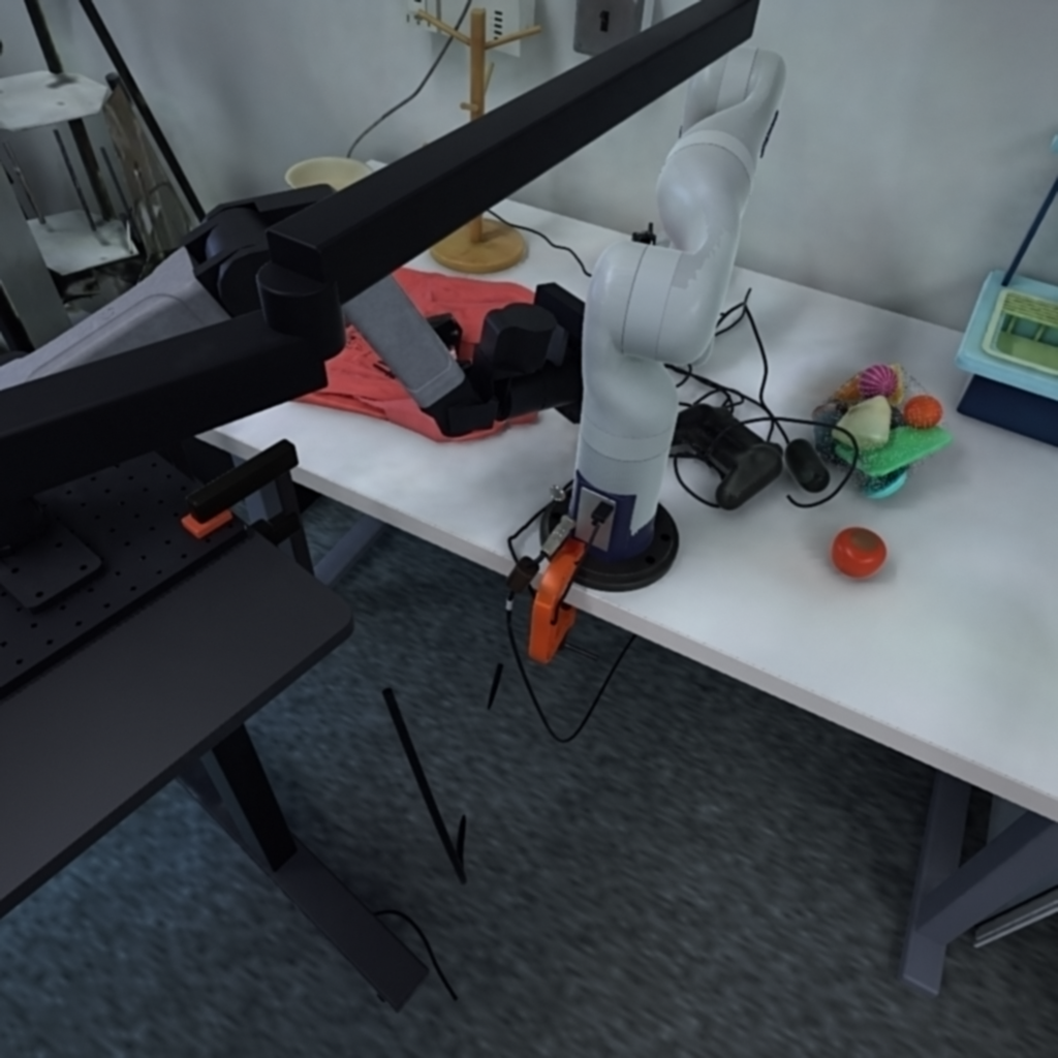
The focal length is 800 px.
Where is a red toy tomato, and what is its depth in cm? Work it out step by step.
Location: (852, 548)
Edges: (847, 575), (869, 530)
Apparent span = sqrt((869 - 847)**2 + (575 - 530)**2) = 50 px
True span ~ 5.6 cm
Depth = focal length * true span / apparent span = 800 * 5.6 / 50 = 89.6 cm
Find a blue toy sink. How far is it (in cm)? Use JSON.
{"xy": [998, 341], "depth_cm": 113.7}
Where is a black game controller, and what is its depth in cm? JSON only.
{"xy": [758, 471], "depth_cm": 94.0}
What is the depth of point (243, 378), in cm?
22.0
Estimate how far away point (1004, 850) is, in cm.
114.7
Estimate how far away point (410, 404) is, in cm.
100.3
